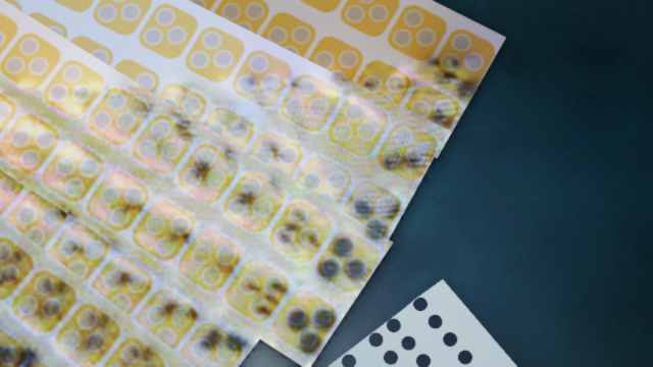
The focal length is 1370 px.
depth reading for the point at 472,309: 712 millimetres
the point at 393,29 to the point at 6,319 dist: 261 millimetres
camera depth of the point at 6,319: 713 millimetres
